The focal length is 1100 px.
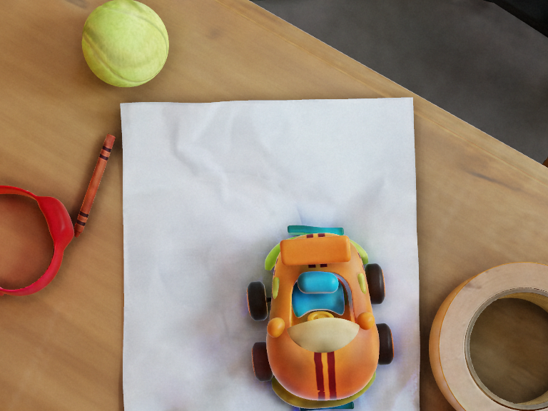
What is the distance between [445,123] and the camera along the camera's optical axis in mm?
822

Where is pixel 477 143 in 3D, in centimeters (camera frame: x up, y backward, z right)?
(4.6, -81.9, 15.1)

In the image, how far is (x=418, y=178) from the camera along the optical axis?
81.3cm

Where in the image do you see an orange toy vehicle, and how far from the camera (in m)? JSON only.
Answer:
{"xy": [314, 292], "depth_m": 0.753}

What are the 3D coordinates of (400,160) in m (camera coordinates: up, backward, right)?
(0.033, -0.806, 0.092)

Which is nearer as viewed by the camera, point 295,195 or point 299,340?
point 299,340

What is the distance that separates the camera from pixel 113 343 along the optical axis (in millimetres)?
798

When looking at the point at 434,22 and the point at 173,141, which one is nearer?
the point at 173,141

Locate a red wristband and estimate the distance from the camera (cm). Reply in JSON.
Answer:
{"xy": [53, 205], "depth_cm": 78.5}

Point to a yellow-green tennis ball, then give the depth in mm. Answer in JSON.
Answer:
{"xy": [140, 51], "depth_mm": 772}

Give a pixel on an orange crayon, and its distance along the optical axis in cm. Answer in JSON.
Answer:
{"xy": [89, 193], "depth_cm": 80.4}

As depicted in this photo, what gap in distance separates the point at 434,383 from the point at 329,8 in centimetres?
89.4

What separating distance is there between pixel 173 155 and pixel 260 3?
2.691ft

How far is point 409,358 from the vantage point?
2.556ft

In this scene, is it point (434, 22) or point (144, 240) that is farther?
point (434, 22)

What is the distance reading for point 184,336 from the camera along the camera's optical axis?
0.796 metres

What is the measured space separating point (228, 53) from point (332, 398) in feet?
0.876

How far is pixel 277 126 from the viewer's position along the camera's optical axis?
80.9 cm

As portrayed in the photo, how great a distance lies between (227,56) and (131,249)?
16.1cm

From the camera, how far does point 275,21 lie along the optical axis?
32.92 inches

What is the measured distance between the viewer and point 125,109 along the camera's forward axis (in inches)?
31.68
